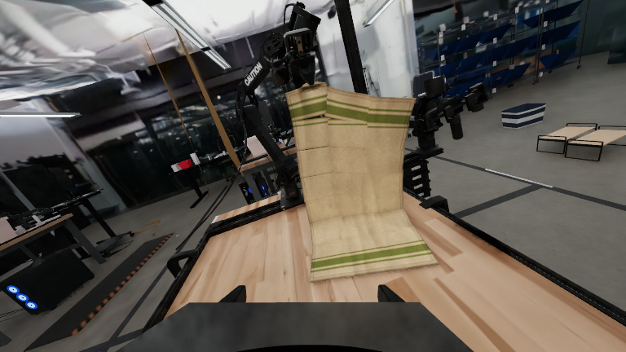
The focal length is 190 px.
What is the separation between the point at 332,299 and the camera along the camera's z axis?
37.0 centimetres

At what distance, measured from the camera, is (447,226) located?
0.45 m

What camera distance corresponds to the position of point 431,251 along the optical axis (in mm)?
400

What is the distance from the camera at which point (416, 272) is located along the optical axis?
0.37m

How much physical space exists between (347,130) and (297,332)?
46.1 cm

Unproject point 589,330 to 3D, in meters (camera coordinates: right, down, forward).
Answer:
(0.339, 0.189, 0.234)

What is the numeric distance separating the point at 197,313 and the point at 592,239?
199.5 centimetres

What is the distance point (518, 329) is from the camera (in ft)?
0.83

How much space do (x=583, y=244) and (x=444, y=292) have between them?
1558 mm

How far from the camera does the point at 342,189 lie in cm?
51.7

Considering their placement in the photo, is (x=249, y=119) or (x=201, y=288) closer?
(x=201, y=288)

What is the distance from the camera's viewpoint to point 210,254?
0.64m

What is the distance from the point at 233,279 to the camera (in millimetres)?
500

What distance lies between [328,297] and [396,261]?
156mm

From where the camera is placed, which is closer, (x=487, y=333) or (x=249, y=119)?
(x=487, y=333)

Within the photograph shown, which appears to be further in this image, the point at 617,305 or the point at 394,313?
the point at 617,305

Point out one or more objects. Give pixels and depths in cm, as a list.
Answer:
- tea towel (362, 148): 46.4 cm

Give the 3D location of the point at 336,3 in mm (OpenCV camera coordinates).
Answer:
(74, -553, 613)
